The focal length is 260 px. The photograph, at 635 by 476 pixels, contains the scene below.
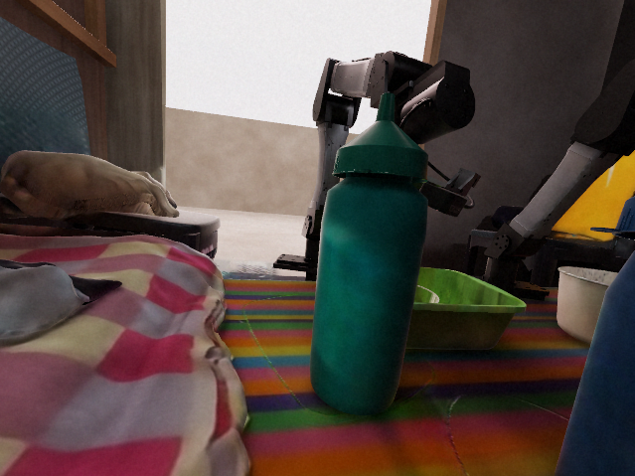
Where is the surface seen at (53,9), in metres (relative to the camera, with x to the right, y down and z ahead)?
(-0.719, -0.621, 0.702)

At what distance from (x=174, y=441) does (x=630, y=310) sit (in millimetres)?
298

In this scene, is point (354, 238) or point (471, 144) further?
point (471, 144)

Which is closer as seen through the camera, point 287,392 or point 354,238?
point 354,238

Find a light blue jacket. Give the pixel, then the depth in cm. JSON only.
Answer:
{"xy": [54, 292], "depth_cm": 23.7}

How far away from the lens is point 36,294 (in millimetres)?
228

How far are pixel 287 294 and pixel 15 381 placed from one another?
1.185ft

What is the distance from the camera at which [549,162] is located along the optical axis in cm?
157.3

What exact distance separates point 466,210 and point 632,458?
1595 millimetres

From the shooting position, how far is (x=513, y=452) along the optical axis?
0.702 ft

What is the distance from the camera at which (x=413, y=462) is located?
0.649 ft

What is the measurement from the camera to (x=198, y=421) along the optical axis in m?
0.20

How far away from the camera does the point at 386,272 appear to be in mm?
206

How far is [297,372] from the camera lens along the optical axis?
28.6 cm

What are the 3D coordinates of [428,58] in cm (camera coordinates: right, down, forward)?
(58.0, -93.5, 134.5)

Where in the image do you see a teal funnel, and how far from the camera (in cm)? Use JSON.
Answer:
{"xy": [394, 148], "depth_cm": 19.8}

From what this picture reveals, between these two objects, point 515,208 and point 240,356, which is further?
point 515,208

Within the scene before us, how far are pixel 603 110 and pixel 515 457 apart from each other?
55.0cm

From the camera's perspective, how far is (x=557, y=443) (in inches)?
8.92

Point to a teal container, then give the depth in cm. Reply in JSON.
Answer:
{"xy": [351, 262], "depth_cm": 21.0}
